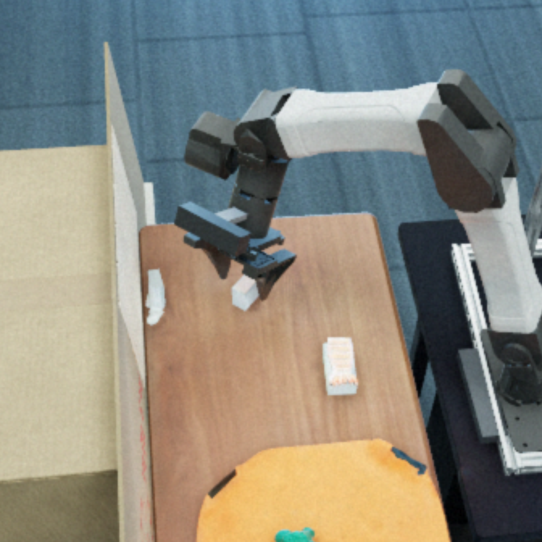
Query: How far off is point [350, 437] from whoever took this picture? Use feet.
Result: 4.2
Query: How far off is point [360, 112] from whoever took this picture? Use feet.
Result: 3.7
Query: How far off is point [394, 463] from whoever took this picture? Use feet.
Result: 4.0
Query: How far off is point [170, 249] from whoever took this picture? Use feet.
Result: 4.8
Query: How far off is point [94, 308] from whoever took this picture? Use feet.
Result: 4.0
